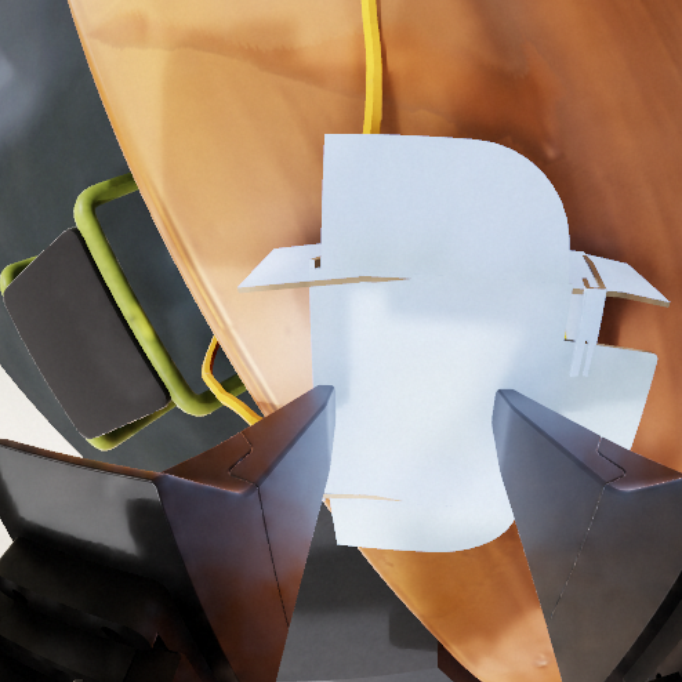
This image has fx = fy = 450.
Operator: Please determine how far apart the yellow-orange cord seen at (239, 405) and the cardboard blank seen at (432, 251) are. Use centimeters. Roughly is fine. Just the number.
Robot: 9
Operator: How far is the spot at pixel (599, 384) away from the stool seen at (105, 363) in centimeters? Roughly is fine. Just the number.
Robot: 47
Operator: What distance is the stool seen at (105, 363) from the camera at in centimeters? Roughly is fine. Just the number.
Robot: 44
Operator: Depth of the yellow-orange cord seen at (239, 405) from the viewer in centimeters? Roughly is fine. Just the number.
Robot: 16
Operator: Is the spot at pixel (496, 504) more distant from the camera than 6 cm? (yes/no)
Robot: Yes
Operator: For this image, is the camera closer to the spot at pixel (566, 521) or not, when compared with the spot at pixel (599, 384)? (yes/no)
Robot: Yes
Operator: I'd like the distance from the camera to the cardboard blank seen at (432, 251). Use centimeters. Roughly is fine. Just the number.
Robot: 9
Operator: the depth at the spot at pixel (91, 274) in centimeters? Roughly is fine. Just the number.
Robot: 40
